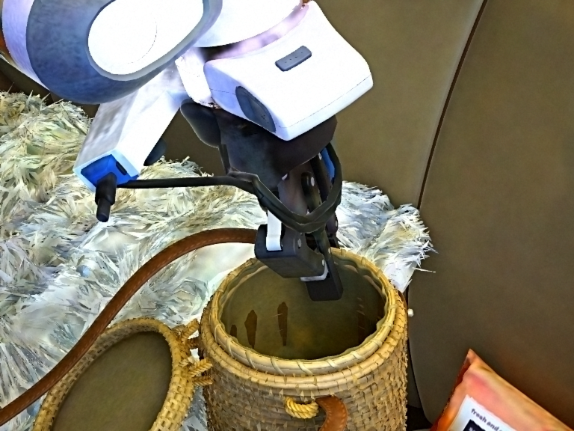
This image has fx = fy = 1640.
is the spot at pixel (297, 342) further away than 2 metres from cam nope
is the spot at pixel (22, 418) further away than 1.9 metres from cam nope
is the spot at pixel (443, 143) further away than 0.58 metres from cam yep
is the spot at pixel (512, 319) further away than 2.9 metres from cam nope
is the spot at pixel (554, 319) further away than 0.54 metres from cam yep
is the spot at pixel (376, 22) further away than 0.8 metres from cam yep
